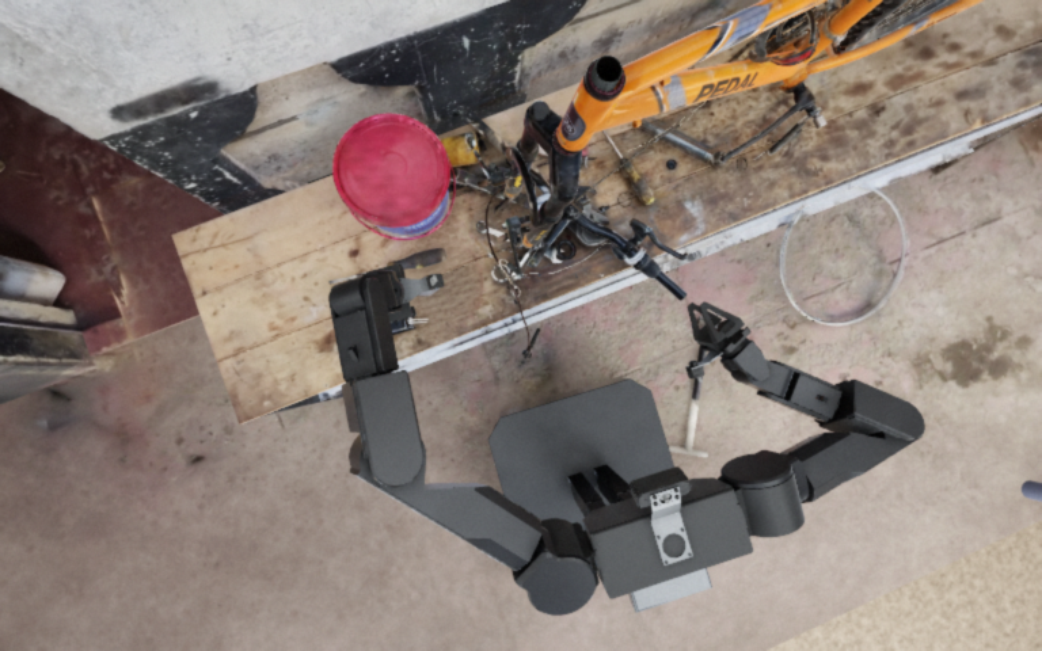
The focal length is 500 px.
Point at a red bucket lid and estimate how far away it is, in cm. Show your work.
Location: (376, 163)
Edge pixels: (350, 128), (432, 211)
Size in the image = √((432 - 350)² + (211 - 128)²) = 117 px
Physical size ≈ 21.3 cm
Distance = focal length × physical size / size in the image = 500 × 21.3 / 117 = 91.0 cm
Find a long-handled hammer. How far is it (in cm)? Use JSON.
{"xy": [691, 426], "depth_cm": 200.9}
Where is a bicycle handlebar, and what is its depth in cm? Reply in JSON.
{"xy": [645, 266], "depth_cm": 108.3}
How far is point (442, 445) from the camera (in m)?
1.987
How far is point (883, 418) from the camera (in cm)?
98.9
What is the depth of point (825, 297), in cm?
211.3
